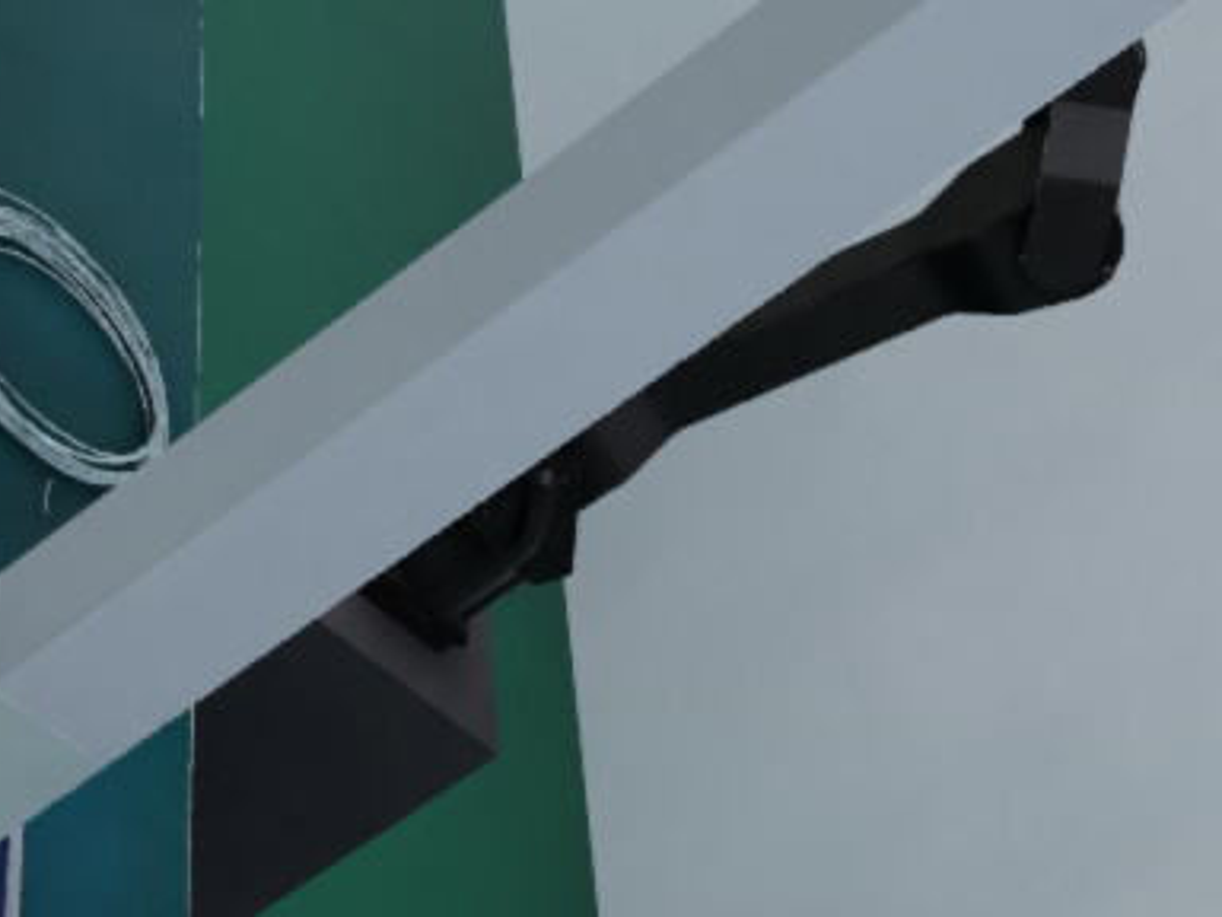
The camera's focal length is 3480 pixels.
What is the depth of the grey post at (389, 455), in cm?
84.0
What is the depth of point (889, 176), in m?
0.761
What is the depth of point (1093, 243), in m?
1.539
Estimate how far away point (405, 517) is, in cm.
82.2
